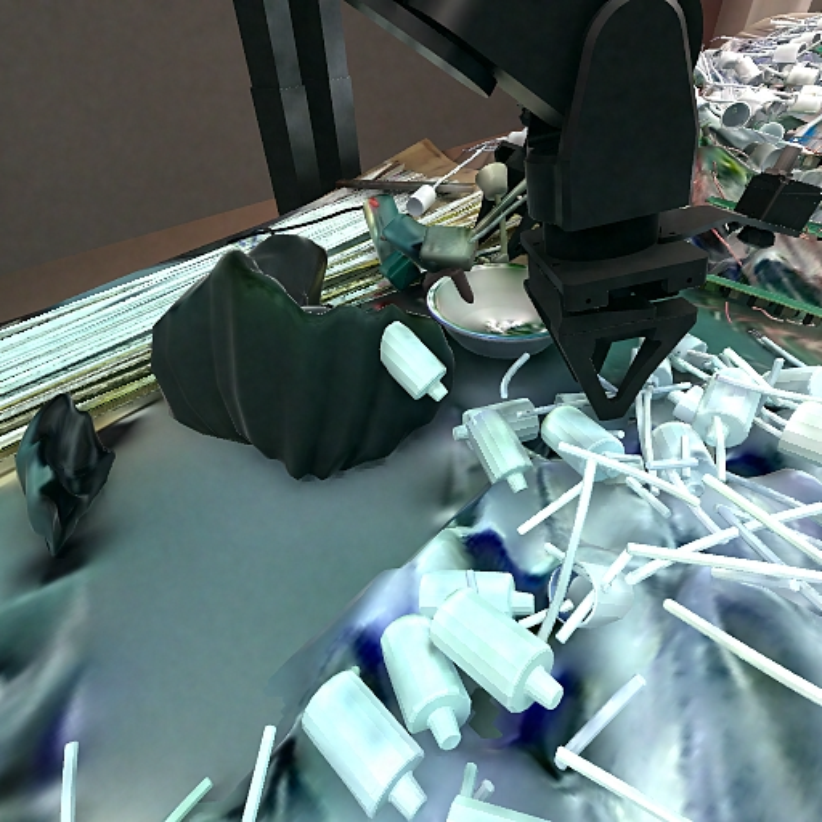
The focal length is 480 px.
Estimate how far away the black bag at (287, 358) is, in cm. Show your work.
Real size ≈ 17.4 cm
Endpoints: (186, 292), (406, 436)
Apparent size = √((406 - 186)² + (436 - 292)²) = 263 px
Distance from the camera = focal length · real size / apparent size = 480 · 17.4 / 263 = 31.8 cm
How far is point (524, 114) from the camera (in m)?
0.415
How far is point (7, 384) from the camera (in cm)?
39.0
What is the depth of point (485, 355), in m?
0.386
